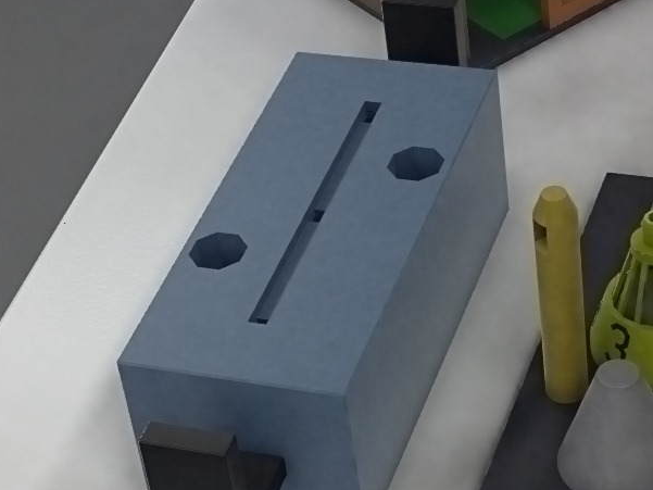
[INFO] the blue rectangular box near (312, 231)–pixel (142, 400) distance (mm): 120
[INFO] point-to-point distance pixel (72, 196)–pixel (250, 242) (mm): 1553
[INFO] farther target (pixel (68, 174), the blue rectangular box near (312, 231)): pixel (68, 174)
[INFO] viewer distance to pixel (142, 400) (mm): 1010
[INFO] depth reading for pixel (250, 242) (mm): 1053
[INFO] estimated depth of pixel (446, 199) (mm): 1077
